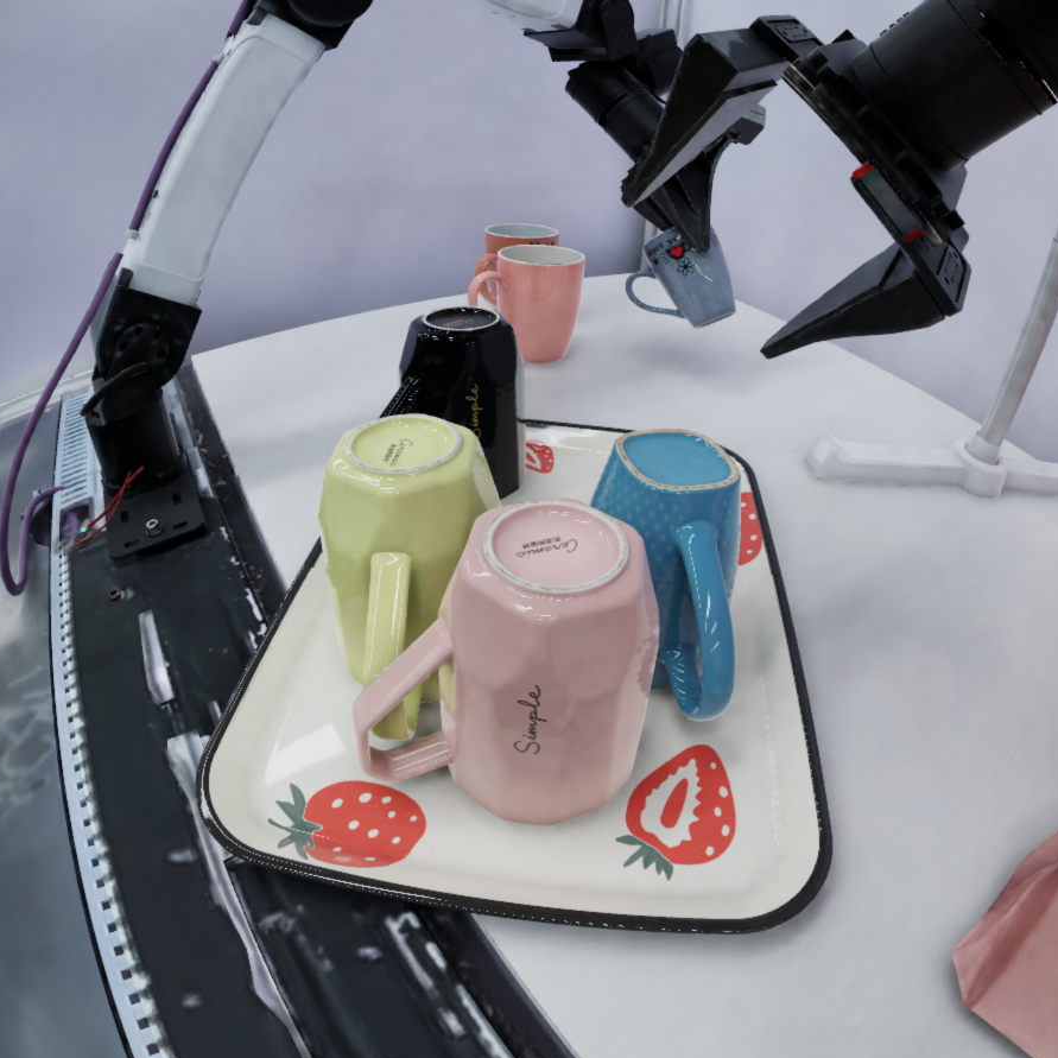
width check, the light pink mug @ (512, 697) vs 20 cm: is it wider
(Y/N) N
